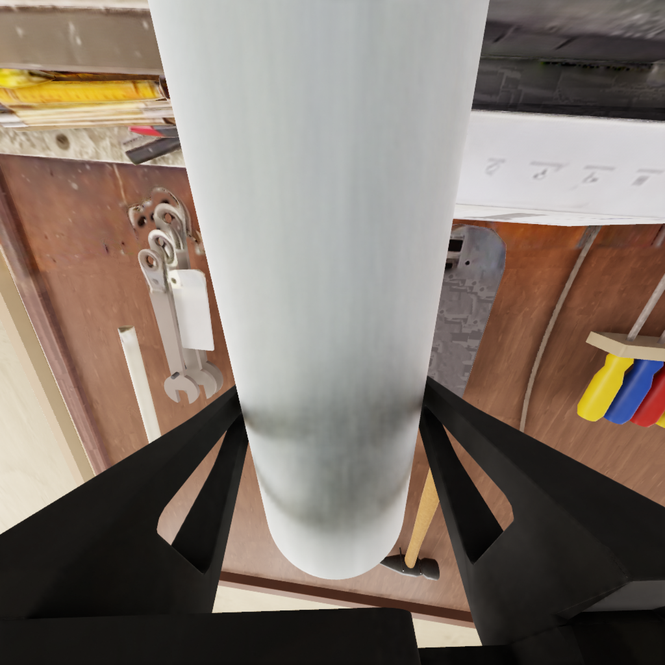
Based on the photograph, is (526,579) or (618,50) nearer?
(526,579)

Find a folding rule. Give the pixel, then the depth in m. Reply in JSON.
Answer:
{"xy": [69, 109], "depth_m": 0.221}

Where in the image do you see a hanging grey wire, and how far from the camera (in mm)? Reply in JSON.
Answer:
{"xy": [534, 369], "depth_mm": 313}

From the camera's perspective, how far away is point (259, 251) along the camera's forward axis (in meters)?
0.049

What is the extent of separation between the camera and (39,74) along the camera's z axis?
0.208 metres

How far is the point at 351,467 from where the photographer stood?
0.237 feet

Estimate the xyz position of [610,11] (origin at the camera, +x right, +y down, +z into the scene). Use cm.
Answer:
(10.9, -12.6, 9.5)

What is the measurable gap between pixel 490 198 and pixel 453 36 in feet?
0.403

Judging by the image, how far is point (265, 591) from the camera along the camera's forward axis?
0.561m

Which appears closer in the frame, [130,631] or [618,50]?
[130,631]

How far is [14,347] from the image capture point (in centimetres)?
40.7

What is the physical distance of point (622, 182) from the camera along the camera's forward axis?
12.4 centimetres

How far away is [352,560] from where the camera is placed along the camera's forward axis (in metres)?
0.094

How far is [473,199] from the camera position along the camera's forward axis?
13.8 centimetres

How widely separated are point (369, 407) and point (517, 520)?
3.9cm

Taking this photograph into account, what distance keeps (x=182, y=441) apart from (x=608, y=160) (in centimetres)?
21.5

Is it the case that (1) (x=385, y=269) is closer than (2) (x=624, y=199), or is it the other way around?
(1) (x=385, y=269)

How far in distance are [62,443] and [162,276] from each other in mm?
505

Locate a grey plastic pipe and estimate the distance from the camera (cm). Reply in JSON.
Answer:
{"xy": [345, 335], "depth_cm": 5.4}

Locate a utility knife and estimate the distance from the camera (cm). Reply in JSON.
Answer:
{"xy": [156, 131], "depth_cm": 23.0}

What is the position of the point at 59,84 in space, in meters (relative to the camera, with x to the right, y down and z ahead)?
(-0.237, -0.215, 0.209)
